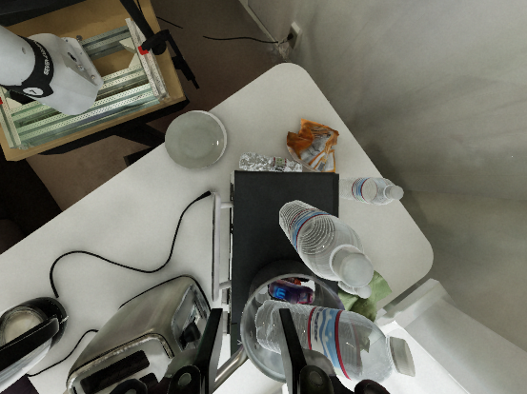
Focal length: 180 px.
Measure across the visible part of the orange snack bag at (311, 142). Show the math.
Actual span ≈ 14.3 cm
Endpoints: (309, 169), (314, 121)
Span in the image = sqrt((314 - 309)^2 + (169 - 121)^2) = 48 px
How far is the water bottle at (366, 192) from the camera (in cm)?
41.8
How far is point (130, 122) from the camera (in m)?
0.656
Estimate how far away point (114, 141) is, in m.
1.272
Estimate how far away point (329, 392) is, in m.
0.064
